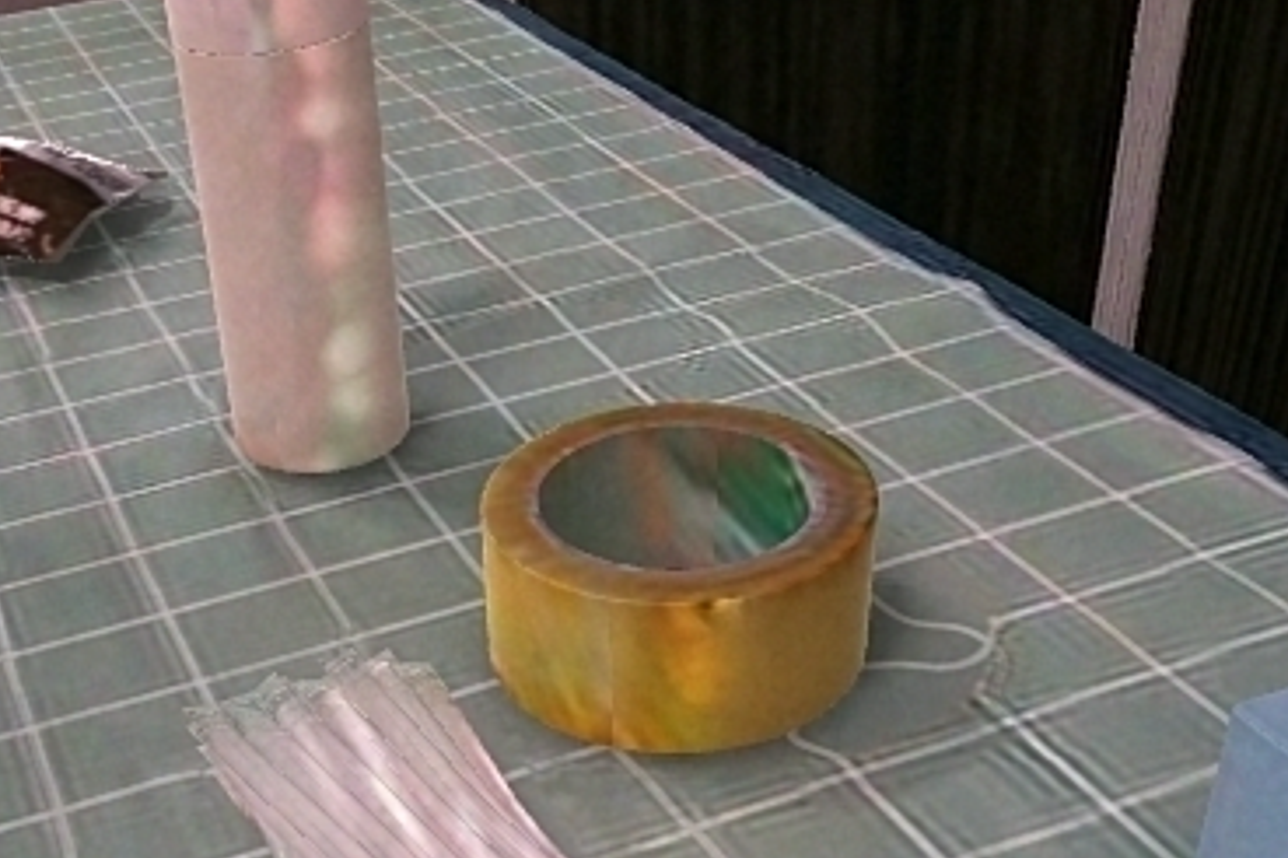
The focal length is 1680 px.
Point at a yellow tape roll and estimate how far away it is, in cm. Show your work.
Position in the image: (596, 590)
Edges: (487, 577), (871, 577)
Span in the image = 871 - 487 = 384 px
Real span: about 9.9 cm
Depth = focal length * real span / span in the image = 1680 * 9.9 / 384 = 43.3 cm
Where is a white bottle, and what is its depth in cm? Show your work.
Position in the image: (285, 204)
Edges: (273, 53), (326, 471)
Span in the image = sqrt((326 - 273)^2 + (471 - 53)^2) = 421 px
Real span: about 13.6 cm
Depth = focal length * real span / span in the image = 1680 * 13.6 / 421 = 54.3 cm
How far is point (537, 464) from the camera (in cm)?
46.5
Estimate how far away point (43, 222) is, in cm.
73.0
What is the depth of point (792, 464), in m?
0.460
